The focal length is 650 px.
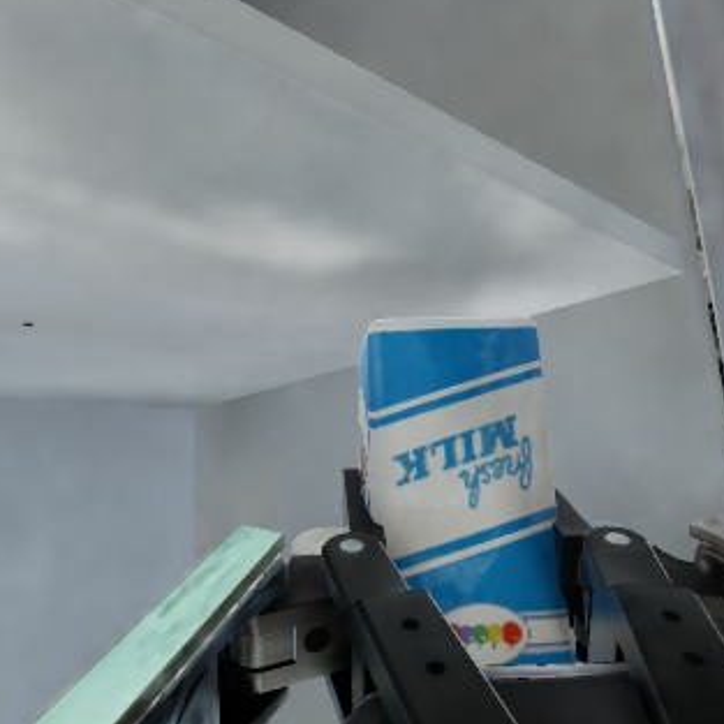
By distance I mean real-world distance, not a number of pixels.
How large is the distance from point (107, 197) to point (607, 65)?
15.9cm

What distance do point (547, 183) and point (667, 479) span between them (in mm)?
90

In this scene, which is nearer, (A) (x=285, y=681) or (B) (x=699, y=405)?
(A) (x=285, y=681)

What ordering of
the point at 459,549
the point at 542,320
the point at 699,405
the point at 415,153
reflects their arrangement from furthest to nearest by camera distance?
the point at 542,320
the point at 699,405
the point at 459,549
the point at 415,153

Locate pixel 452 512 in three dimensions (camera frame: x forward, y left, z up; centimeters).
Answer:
(13.5, -1.8, -3.1)

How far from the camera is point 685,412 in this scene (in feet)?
0.574

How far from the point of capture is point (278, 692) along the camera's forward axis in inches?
4.57

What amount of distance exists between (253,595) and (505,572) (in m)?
0.054

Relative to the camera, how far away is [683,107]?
19.4cm

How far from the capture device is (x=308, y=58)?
9.2cm

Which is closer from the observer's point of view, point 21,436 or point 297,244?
point 297,244

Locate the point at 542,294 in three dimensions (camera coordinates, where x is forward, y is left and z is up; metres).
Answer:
(0.191, -0.052, 0.019)

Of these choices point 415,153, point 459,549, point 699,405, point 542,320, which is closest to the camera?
point 415,153

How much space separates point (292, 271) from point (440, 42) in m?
0.147

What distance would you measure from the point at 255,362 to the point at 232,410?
0.088 meters

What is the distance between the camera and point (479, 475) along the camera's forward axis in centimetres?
13.7

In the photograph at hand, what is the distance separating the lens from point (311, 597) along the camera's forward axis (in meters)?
0.115

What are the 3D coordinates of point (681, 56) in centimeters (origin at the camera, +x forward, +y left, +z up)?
(19.6, -9.3, 9.0)

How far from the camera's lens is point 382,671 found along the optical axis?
86 millimetres

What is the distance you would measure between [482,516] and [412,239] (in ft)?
0.201

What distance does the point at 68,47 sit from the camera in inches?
3.12

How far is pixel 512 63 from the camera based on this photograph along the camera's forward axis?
0.228m
